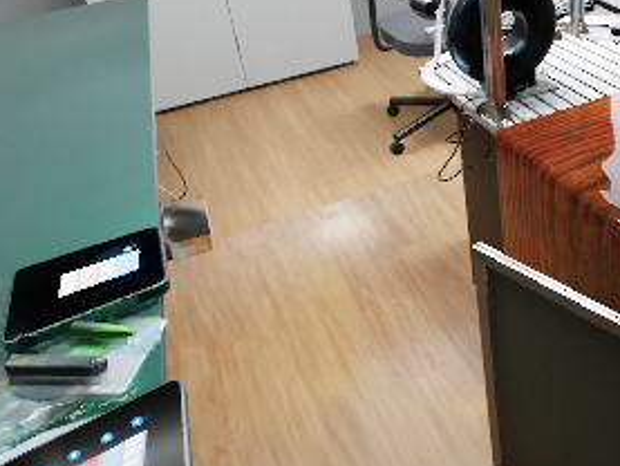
1. How far does the camera sit from the spot at (113,227)?
A. 272 cm
B. 138 cm
B. 138 cm
2. Camera-to-spot at (477,75) range?
A. 152 cm
B. 291 cm
A. 152 cm
3. Which is closer: the spot at (10,453), the spot at (616,142)?
A. the spot at (10,453)
B. the spot at (616,142)
A. the spot at (10,453)
4. Looking at this photo, is the spot at (233,211) or the spot at (524,395) farther from where the picture was taken?
A. the spot at (524,395)
B. the spot at (233,211)
B. the spot at (233,211)
5. Estimate the distance between the camera and the spot at (193,218).
A. 151 cm
B. 271 cm
B. 271 cm
6. The spot at (113,227) is how far from the spot at (524,395)?
A. 125 cm
B. 80 cm
B. 80 cm
